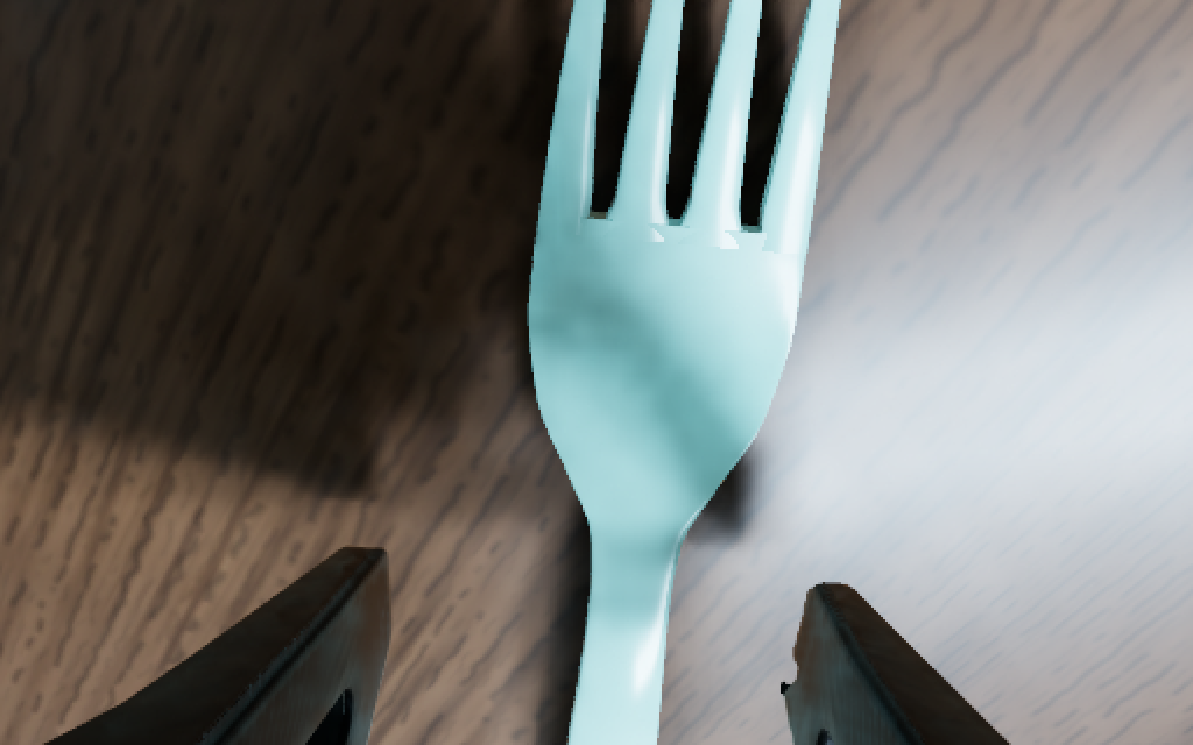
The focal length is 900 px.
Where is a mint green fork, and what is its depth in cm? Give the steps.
Pixel: (627, 331)
Endpoints: (531, 349), (778, 382)
Apparent size = sqrt((778 - 531)**2 + (382 - 349)**2) = 249 px
Physical size ~ 2.6 cm
Depth = focal length * physical size / apparent size = 900 * 2.6 / 249 = 9.4 cm
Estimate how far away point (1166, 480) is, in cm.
10.1
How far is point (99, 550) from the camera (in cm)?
11.5
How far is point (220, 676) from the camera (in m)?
0.064
